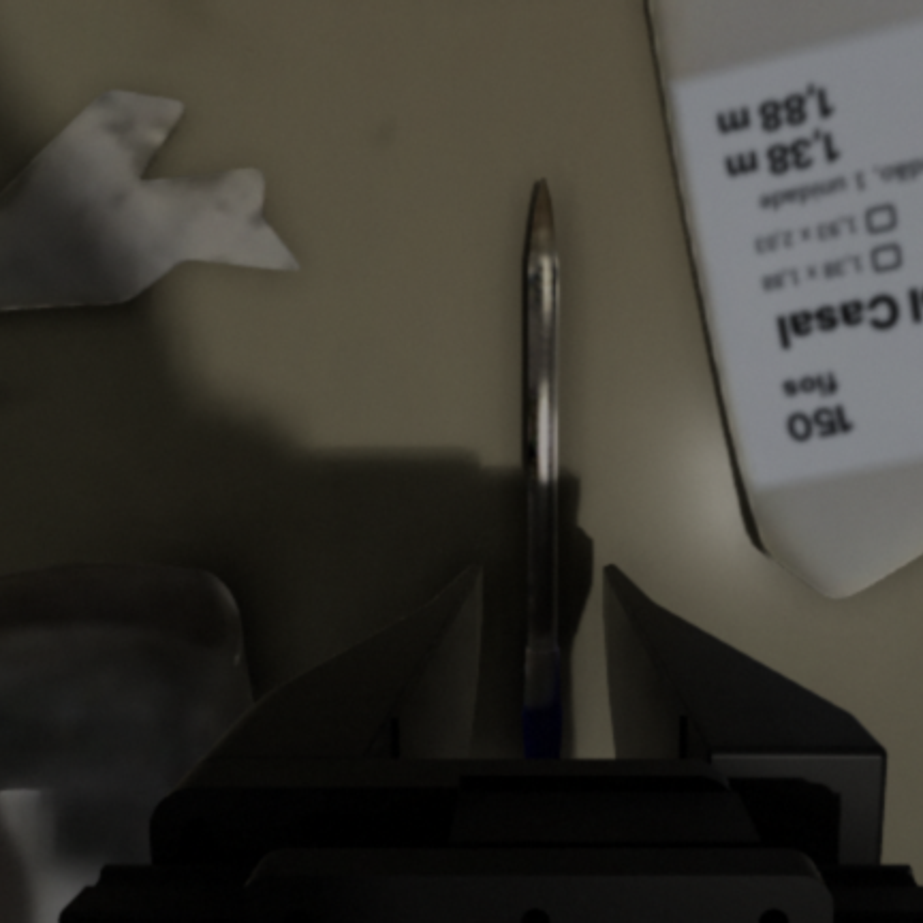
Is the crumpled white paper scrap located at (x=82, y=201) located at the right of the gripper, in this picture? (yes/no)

no

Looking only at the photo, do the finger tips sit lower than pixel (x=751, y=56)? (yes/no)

Yes.

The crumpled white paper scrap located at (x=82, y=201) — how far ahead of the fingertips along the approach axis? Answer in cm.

That'd be 0.6 cm.

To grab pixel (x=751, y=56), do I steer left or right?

Right, judging by the image.

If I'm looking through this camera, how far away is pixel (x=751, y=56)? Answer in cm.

Approximately 14.1 cm.

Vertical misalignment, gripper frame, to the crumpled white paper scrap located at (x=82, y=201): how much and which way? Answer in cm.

Around 8.9 cm up, I think.

